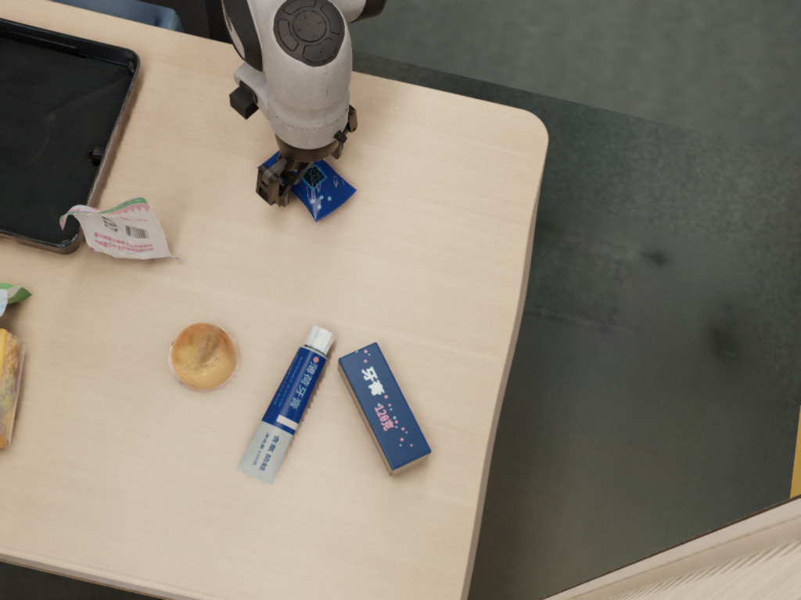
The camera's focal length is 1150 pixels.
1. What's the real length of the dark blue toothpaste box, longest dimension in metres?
Approximately 0.15 metres
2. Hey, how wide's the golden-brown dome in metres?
Approximately 0.08 metres
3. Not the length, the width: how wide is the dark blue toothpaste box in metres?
Approximately 0.06 metres
